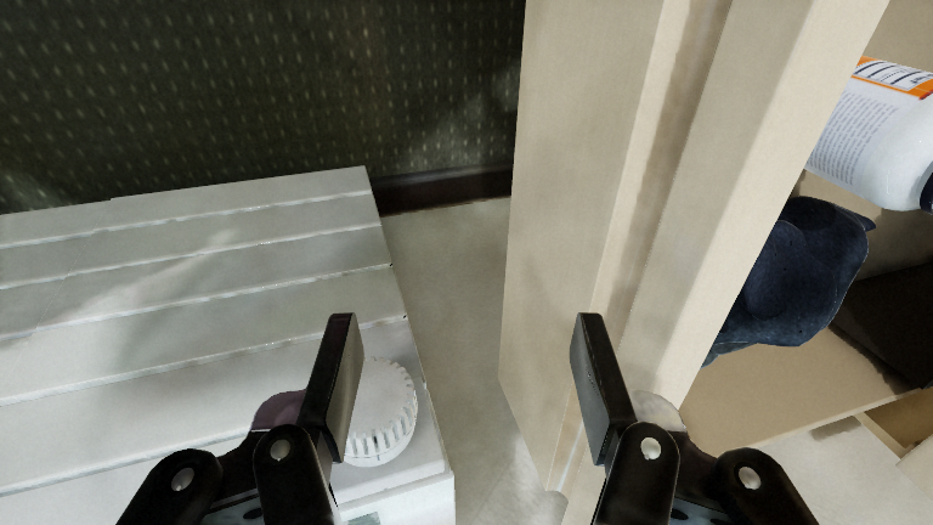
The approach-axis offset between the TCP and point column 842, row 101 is 0.083 meters.
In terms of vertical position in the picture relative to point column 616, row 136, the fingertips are further down.
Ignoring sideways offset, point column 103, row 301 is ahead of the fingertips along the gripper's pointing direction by 0.186 meters.
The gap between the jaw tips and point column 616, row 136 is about 0.077 meters.
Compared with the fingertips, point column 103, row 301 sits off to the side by 0.322 meters left.
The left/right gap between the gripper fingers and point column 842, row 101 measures 0.154 meters right.
